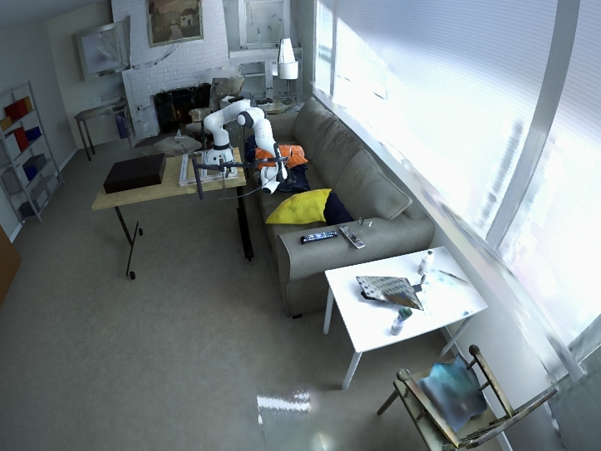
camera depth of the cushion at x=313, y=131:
2.8 m
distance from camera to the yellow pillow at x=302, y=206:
2.1 m
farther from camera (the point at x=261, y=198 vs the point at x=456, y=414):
the point at x=261, y=198
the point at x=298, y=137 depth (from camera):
3.0 m
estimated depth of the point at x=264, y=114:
1.9 m
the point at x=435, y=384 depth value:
1.1 m
